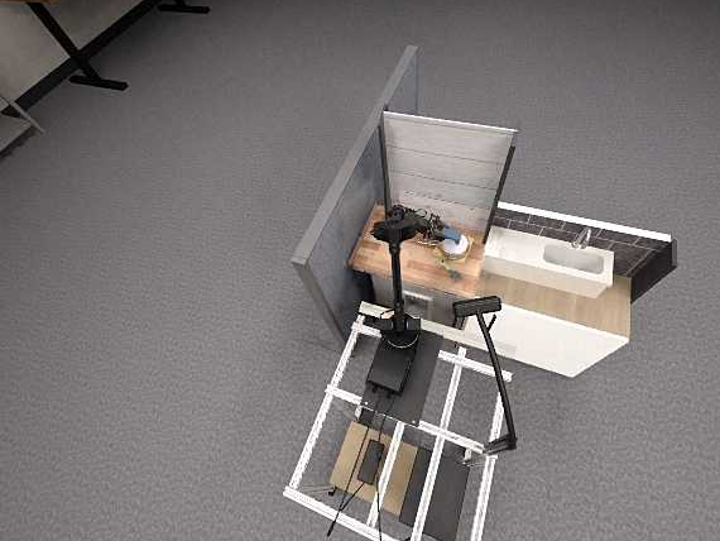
Which of these is closer to the viewer: the spot at pixel x=618, y=210 or the spot at pixel x=390, y=228?
That's the spot at pixel x=390, y=228.

Does the camera see the spot at pixel x=233, y=233 from a shorter distance than the spot at pixel x=427, y=352? Return a boolean.
False

From where this photo was taken, how far away is the spot at pixel x=694, y=238?
The camera is 1.72 m from the spot at pixel x=694, y=238.

So how far away from us is the spot at pixel x=171, y=362 in this picture?
The depth is 1.76 m.

Measure the spot at pixel x=390, y=228 to the spot at pixel x=427, y=352, straight line.
That's roughly 0.39 m.

Depth to the spot at pixel x=292, y=374, please.
Maybe 1.65 m.

Find the distance between the spot at pixel x=292, y=374 and the spot at pixel x=618, y=210.
Roughly 1.85 m.

